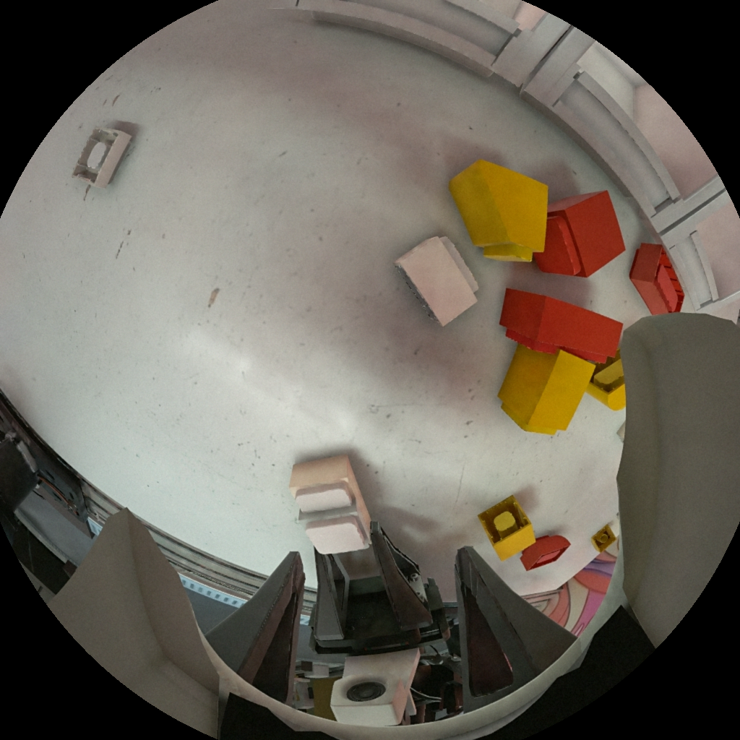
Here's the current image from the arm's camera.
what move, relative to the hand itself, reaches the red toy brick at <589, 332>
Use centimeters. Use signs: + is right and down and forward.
9.9, -8.4, 3.8
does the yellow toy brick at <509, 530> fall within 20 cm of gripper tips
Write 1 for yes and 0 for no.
1
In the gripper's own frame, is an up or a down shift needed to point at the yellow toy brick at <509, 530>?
down
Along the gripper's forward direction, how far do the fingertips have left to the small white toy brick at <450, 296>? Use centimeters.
4.7
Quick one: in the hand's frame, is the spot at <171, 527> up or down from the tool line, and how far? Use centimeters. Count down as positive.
7.8
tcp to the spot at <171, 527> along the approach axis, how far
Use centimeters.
5.4
